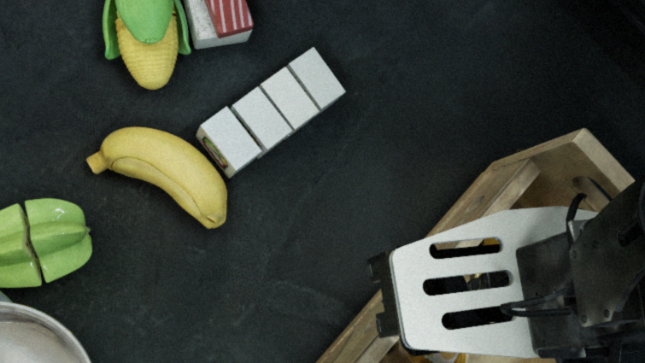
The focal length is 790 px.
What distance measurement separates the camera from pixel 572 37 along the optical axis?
1.951ft

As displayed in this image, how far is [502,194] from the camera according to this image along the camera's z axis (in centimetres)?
48.6

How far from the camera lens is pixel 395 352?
1.703ft

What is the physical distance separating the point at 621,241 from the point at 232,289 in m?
0.298

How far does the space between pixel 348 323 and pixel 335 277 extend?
32 millimetres

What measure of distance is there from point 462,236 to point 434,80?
0.247 m

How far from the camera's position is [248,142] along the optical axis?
489 mm

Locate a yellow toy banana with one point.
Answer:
(137,150)

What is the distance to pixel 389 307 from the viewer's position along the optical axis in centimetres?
32.7

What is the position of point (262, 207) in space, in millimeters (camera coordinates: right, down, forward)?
(-39, 18, 523)

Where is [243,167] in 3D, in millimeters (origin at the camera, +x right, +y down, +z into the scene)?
(-52, -9, 523)

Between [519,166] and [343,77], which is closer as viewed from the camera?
[519,166]

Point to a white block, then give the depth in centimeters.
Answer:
[227, 136], 48.6 centimeters

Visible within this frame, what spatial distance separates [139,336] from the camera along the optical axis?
0.494m

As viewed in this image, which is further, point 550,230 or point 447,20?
point 447,20

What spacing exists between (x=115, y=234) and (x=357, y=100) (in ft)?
0.607

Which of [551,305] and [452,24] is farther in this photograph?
[452,24]

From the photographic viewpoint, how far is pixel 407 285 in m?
0.322

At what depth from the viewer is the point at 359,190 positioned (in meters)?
0.540
